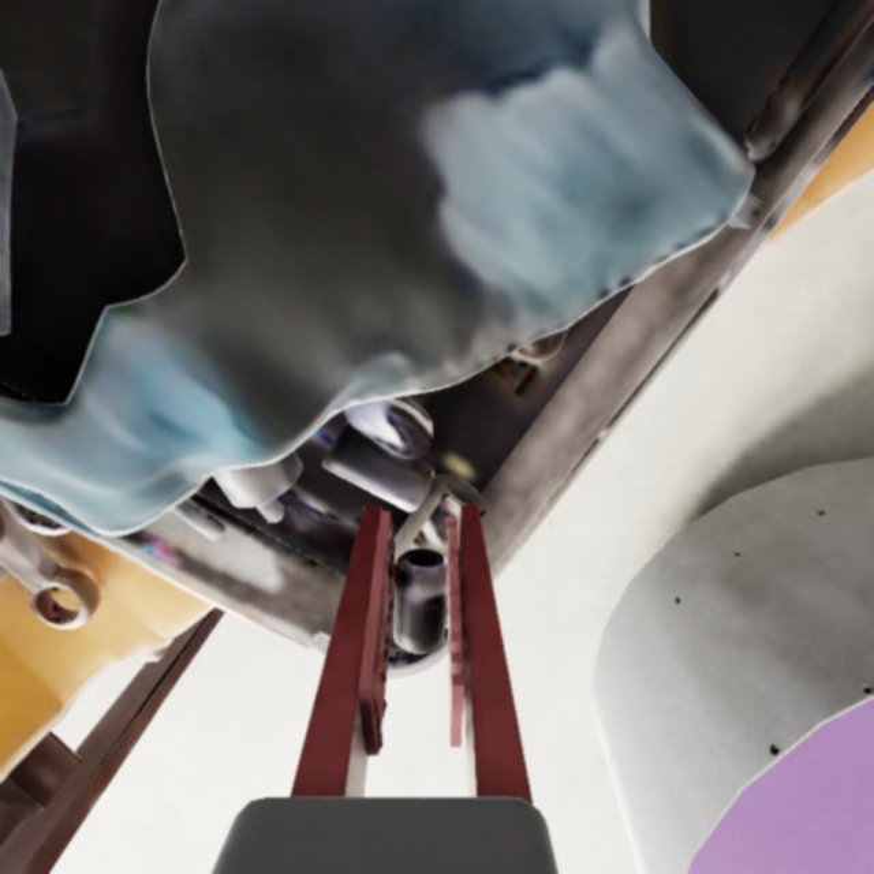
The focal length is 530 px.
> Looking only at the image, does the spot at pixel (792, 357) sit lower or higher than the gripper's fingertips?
higher
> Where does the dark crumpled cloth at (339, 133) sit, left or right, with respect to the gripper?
left
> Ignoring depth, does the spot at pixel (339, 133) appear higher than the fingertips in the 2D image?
yes
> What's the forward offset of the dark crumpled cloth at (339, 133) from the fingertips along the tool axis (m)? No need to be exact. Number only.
0.08
